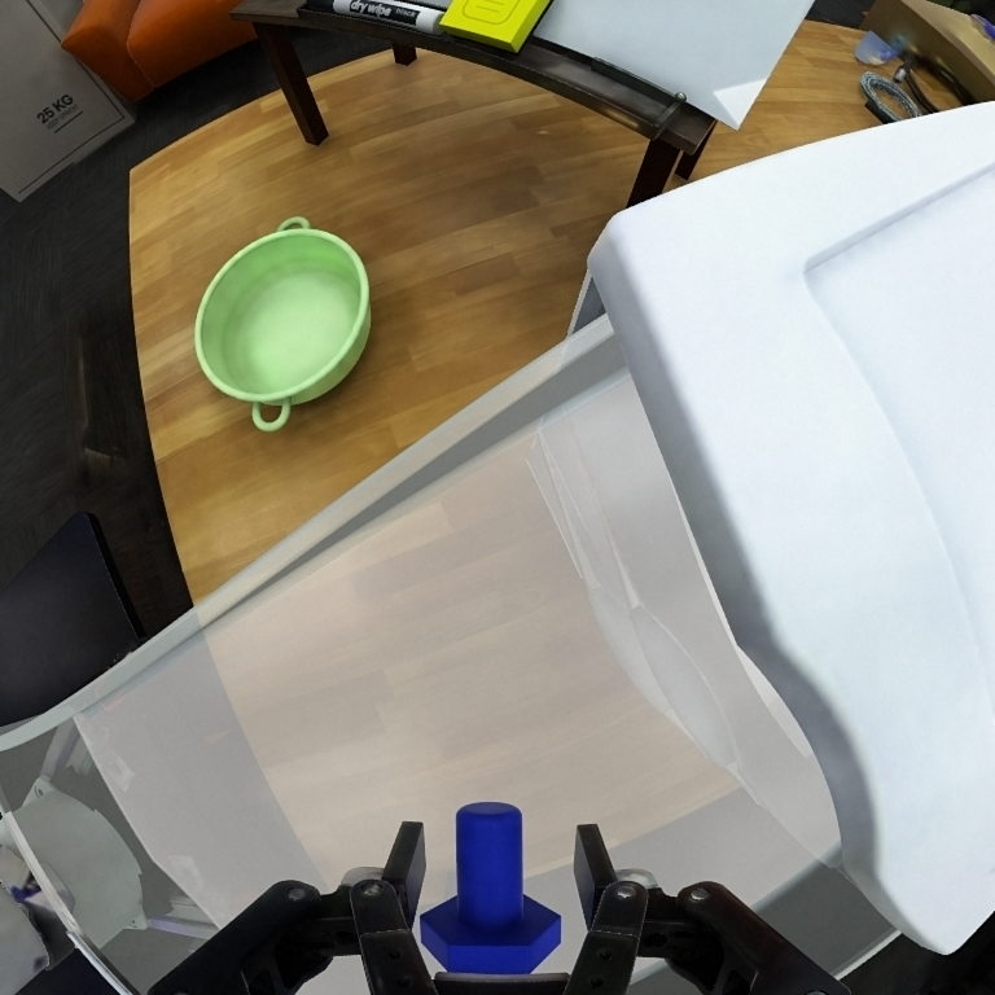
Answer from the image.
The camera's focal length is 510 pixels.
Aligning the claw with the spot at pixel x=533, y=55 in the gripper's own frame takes 0.02 meters right and 0.39 meters up.
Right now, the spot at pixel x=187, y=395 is 0.45 meters from the gripper tips.
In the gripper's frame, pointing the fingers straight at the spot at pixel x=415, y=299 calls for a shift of 0.07 meters left and 0.31 meters up.
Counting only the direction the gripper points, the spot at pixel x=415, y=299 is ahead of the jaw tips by 0.24 meters.
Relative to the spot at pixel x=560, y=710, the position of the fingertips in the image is lower.
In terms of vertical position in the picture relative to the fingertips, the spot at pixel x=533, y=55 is further up.
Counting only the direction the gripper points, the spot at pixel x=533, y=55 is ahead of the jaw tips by 0.04 meters.
